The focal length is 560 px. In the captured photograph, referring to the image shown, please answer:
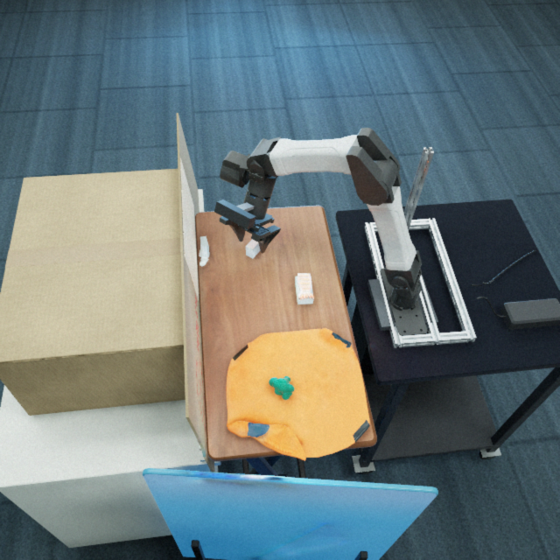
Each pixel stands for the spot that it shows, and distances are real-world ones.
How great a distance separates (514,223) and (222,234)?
0.817 meters

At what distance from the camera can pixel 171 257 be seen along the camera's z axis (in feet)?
3.977

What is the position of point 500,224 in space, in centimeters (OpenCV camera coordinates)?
(61.4, -15.5, 156.9)

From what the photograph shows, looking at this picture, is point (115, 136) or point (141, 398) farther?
point (115, 136)

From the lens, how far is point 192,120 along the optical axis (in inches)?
115.47

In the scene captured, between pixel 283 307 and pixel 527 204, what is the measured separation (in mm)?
1828

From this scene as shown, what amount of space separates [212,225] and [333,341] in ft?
1.487

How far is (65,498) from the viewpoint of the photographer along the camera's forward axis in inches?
50.85

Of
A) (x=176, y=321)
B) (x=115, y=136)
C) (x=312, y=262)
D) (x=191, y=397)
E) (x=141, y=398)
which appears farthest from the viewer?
(x=115, y=136)

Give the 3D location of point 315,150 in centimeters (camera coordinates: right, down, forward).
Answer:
(7.0, -25.5, 111.2)

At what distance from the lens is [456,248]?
1.511 meters

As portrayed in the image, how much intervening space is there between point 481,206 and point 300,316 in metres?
0.680

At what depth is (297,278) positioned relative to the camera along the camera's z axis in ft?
4.372

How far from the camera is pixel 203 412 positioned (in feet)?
3.750

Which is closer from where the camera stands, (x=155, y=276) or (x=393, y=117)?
(x=155, y=276)

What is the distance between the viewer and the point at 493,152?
287.0cm

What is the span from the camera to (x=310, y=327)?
1279mm
